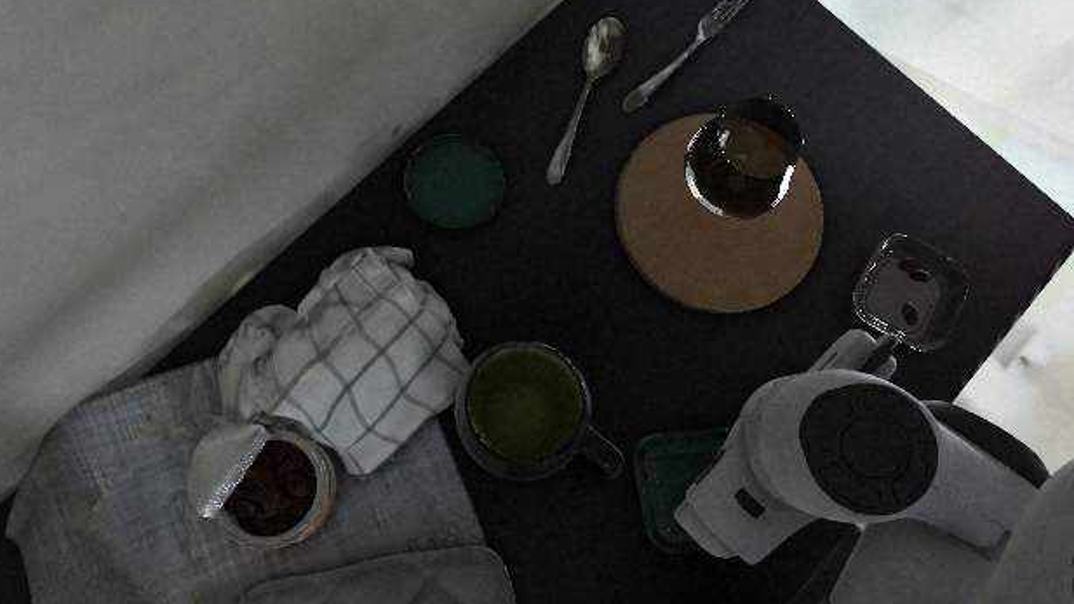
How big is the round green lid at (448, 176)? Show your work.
True size ~ 9.0 cm
Opposite edges: (419, 147), (489, 217)
Size in the image = sqrt((489 - 419)**2 + (217 - 147)**2) = 99 px
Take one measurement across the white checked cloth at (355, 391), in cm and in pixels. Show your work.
True size ~ 14.1 cm
Opposite edges: (298, 306), (396, 452)
Size in the image = sqrt((396 - 298)**2 + (452 - 306)**2) = 176 px
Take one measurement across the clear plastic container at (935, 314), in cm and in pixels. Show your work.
True size ~ 8.5 cm
Opposite edges: (865, 268), (957, 314)
Size in the image = sqrt((957 - 865)**2 + (314 - 268)**2) = 103 px
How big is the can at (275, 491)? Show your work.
True size ~ 11.1 cm
Opposite edges: (194, 451), (326, 517)
Size in the image = sqrt((326 - 194)**2 + (517 - 451)**2) = 148 px
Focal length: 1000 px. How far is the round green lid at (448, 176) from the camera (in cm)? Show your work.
Distance = focal length * true size / size in the image = 1000 * 9.0 / 99 = 90.9 cm
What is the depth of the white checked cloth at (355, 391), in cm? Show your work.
Distance = focal length * true size / size in the image = 1000 * 14.1 / 176 = 80.1 cm
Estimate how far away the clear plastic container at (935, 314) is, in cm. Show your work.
Distance = focal length * true size / size in the image = 1000 * 8.5 / 103 = 82.5 cm
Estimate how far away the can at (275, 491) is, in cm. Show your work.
Distance = focal length * true size / size in the image = 1000 * 11.1 / 148 = 75.0 cm
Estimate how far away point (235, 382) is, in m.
0.77
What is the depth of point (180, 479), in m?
0.79
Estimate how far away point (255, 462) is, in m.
0.78
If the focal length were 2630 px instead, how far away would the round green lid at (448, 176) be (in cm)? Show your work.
Distance = focal length * true size / size in the image = 2630 * 9.0 / 99 = 239.1 cm
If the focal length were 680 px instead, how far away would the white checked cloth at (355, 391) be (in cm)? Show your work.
Distance = focal length * true size / size in the image = 680 * 14.1 / 176 = 54.5 cm
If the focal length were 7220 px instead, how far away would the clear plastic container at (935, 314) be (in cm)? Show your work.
Distance = focal length * true size / size in the image = 7220 * 8.5 / 103 = 595.8 cm
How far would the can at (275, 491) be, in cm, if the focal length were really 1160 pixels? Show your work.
Distance = focal length * true size / size in the image = 1160 * 11.1 / 148 = 87.0 cm
